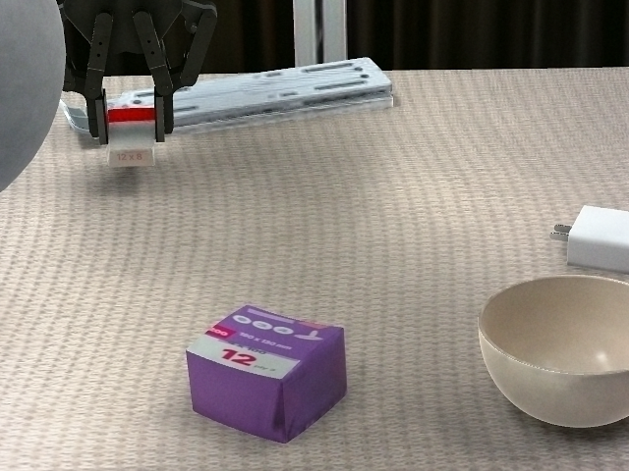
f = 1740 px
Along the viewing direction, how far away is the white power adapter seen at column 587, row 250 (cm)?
115.3 cm.
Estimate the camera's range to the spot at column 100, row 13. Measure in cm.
122.6 cm.
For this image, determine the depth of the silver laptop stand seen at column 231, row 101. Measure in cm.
139.2 cm.
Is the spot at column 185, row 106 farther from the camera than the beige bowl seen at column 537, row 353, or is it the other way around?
The spot at column 185, row 106.
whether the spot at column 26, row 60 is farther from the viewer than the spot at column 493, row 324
No.
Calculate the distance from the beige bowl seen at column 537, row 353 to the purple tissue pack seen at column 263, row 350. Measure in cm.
16.8 cm.
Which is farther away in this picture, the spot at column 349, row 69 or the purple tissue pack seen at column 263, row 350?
The spot at column 349, row 69.
